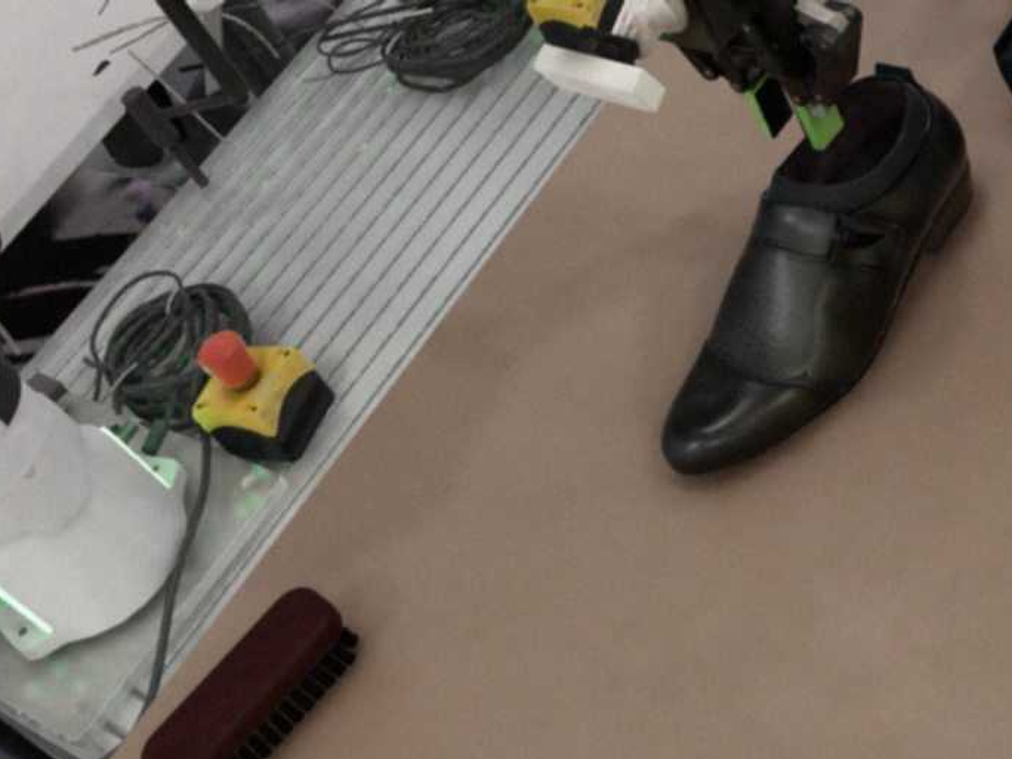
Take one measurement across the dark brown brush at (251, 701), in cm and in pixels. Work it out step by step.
Physical size ≈ 5.8 cm
Edges: (214, 667), (286, 734)
Size in pixels = √((286 − 214)² + (734 − 667)²) = 98 px
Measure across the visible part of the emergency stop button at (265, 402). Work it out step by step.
Physical size ≈ 9.8 cm
Edges: (205, 385), (323, 418)
Size in pixels = √((323 − 205)² + (418 − 385)²) = 123 px
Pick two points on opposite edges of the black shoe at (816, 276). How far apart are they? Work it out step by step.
Physical size ≈ 26.3 cm
Edges: (695, 474), (931, 91)
Size in pixels = √((931 − 695)² + (474 − 91)²) = 450 px
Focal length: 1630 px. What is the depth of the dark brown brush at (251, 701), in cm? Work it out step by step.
Depth = focal length × physical size / size in pixels = 1630 × 5.8 / 98 = 96.5 cm
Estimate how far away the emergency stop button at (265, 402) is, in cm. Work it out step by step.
Depth = focal length × physical size / size in pixels = 1630 × 9.8 / 123 = 129.9 cm
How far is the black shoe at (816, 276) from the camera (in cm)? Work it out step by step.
Depth = focal length × physical size / size in pixels = 1630 × 26.3 / 450 = 95.3 cm
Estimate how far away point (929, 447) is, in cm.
89.9
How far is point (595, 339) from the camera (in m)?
1.063
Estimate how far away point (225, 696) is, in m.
0.936
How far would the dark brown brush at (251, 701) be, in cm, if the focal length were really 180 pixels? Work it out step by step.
Depth = focal length × physical size / size in pixels = 180 × 5.8 / 98 = 10.7 cm
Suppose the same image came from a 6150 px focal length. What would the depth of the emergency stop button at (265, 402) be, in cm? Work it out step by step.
Depth = focal length × physical size / size in pixels = 6150 × 9.8 / 123 = 490.0 cm
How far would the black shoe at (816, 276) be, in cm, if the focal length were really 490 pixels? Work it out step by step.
Depth = focal length × physical size / size in pixels = 490 × 26.3 / 450 = 28.6 cm
